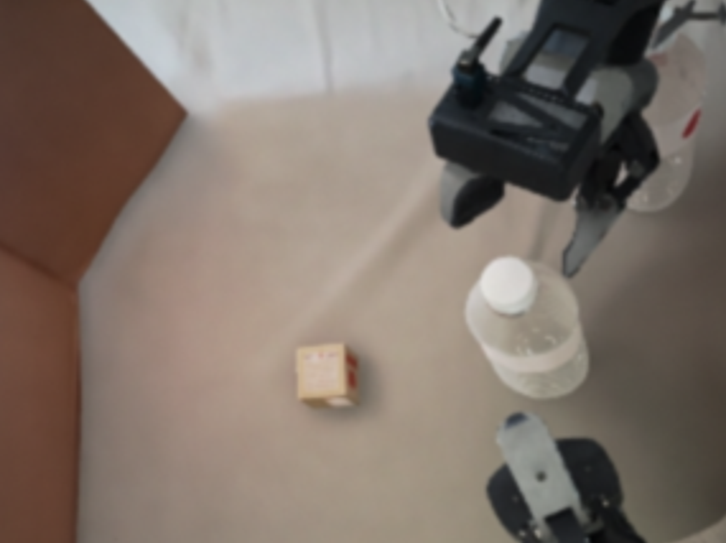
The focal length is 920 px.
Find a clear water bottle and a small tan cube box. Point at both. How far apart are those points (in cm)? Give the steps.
Clear water bottle: at (546, 350), depth ≈ 59.2 cm
Small tan cube box: at (317, 378), depth ≈ 77.7 cm
Offset in the image plane ≈ 13.5 cm
Depth offset = 77.7 - 59.2 = 18.5 cm
Total distance = √(offset in the image plane² + depth offset²) = √(13.5² + 18.5²) = 22.9 cm
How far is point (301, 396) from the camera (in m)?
0.778
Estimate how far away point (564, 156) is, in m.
0.380
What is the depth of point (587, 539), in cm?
36.3
